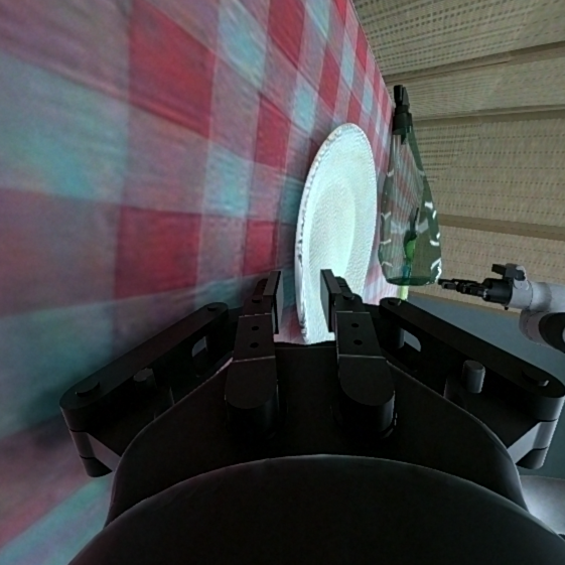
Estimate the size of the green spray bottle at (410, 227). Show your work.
Physical size ≈ 24.1 cm
Edge pixels: (410, 125), (410, 286)
Apparent size = 286 - 125 = 161 px
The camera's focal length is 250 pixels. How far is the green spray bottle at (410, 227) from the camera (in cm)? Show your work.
Depth = focal length × physical size / apparent size = 250 × 24.1 / 161 = 37.4 cm
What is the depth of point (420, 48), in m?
0.656
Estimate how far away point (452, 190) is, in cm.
125.9
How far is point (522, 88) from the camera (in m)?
0.829
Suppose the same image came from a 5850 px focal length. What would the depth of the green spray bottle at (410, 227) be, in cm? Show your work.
Depth = focal length × physical size / apparent size = 5850 × 24.1 / 161 = 875.7 cm
